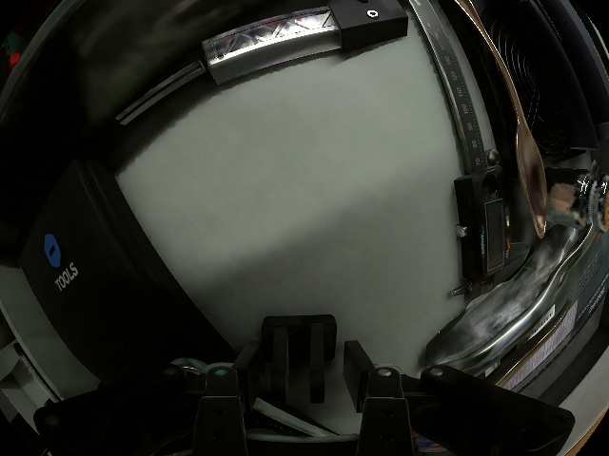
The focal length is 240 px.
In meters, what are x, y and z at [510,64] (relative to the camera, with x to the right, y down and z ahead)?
(0.131, -0.104, 0.090)

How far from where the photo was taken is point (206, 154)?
11.1cm

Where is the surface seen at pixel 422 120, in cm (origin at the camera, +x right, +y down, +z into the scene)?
(6.1, -5.6, 10.8)

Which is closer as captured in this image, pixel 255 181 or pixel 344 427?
pixel 255 181

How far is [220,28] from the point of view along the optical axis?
99mm

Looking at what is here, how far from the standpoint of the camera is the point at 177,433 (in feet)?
0.185

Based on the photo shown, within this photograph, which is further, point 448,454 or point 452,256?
point 448,454

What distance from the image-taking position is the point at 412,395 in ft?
0.205

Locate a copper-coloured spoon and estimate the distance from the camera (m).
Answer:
(530, 165), 0.097 m

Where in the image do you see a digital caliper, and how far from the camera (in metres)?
[490, 220], 0.103 metres

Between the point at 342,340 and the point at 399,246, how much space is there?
0.209 ft

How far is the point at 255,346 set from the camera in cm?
10.5

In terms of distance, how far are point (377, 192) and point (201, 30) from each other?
0.421 ft

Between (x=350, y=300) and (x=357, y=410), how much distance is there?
60 millimetres

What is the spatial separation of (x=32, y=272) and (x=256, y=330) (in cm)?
17.6

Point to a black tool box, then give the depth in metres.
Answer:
[137,292], 0.096 metres

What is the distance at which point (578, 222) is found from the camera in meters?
0.078

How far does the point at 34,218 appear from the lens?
0.288 ft

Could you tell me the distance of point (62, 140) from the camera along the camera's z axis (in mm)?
85
